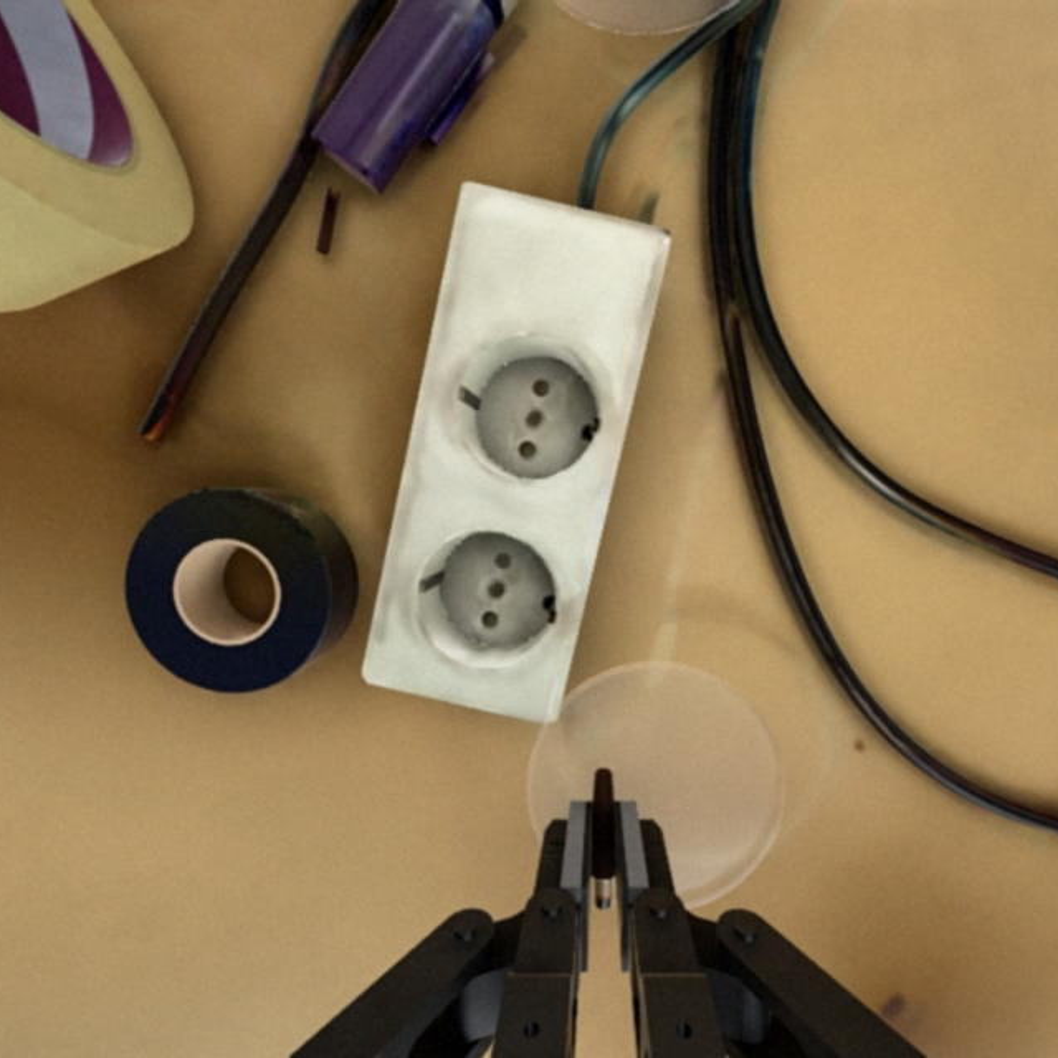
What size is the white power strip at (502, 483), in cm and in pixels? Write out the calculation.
Actual size: about 13.9 cm
Opposite edges: (451, 702), (568, 205)
Apparent size = sqrt((568 - 451)^2 + (702 - 205)^2) = 511 px
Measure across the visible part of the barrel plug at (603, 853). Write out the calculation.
Actual size: about 4.4 cm
Opposite edges: (603, 769), (603, 908)
Apparent size = 908 - 769 = 139 px
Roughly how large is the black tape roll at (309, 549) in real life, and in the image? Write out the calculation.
Actual size: about 6.8 cm
Opposite edges: (241, 488), (241, 692)
Apparent size = 692 - 488 = 204 px
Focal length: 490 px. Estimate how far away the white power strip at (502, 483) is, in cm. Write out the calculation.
Depth = focal length * actual size / apparent size = 490 * 13.9 / 511 = 13.3 cm
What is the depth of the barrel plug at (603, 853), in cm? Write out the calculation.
Depth = focal length * actual size / apparent size = 490 * 4.4 / 139 = 15.5 cm
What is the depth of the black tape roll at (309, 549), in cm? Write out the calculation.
Depth = focal length * actual size / apparent size = 490 * 6.8 / 204 = 16.3 cm
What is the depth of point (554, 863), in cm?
13.3
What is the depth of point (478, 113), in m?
0.168
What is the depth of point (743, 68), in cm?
16.1
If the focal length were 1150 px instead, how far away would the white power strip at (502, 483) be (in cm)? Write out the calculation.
Depth = focal length * actual size / apparent size = 1150 * 13.9 / 511 = 31.3 cm
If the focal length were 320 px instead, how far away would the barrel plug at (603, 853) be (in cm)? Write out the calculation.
Depth = focal length * actual size / apparent size = 320 * 4.4 / 139 = 10.1 cm
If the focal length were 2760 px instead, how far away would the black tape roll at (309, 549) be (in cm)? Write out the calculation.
Depth = focal length * actual size / apparent size = 2760 * 6.8 / 204 = 92.0 cm
